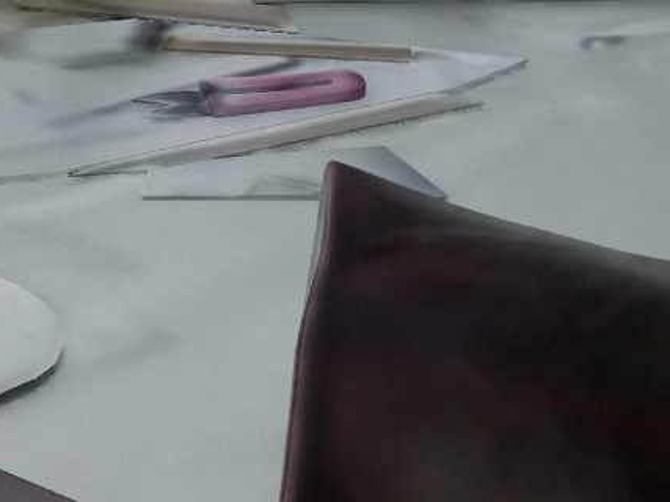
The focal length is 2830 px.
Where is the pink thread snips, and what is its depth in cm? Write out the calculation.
Position in the image: (193, 102)
Endpoints: (139, 102), (365, 87)
Apparent span = √((365 − 139)² + (102 − 87)²) = 226 px
Physical span ≈ 9.6 cm
Depth = focal length × physical span ÷ apparent span = 2830 × 9.6 ÷ 226 = 120.2 cm
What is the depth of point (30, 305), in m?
1.024
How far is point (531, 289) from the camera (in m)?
0.842
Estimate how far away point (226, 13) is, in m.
1.272
